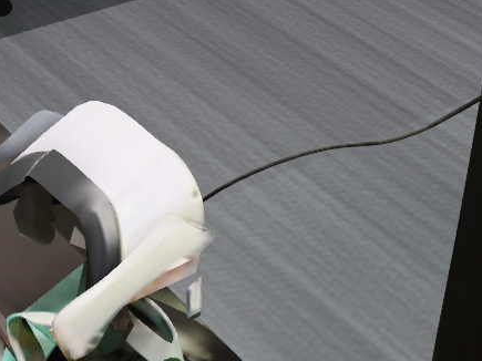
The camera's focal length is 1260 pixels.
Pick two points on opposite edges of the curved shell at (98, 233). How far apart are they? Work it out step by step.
True span ≈ 18.3 cm
Edge pixels: (76, 106), (115, 329)
Span in pixels = sqrt((115 - 76)^2 + (329 - 106)^2) = 226 px
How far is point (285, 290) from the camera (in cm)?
248.3
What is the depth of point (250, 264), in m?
2.549
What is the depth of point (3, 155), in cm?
101.4
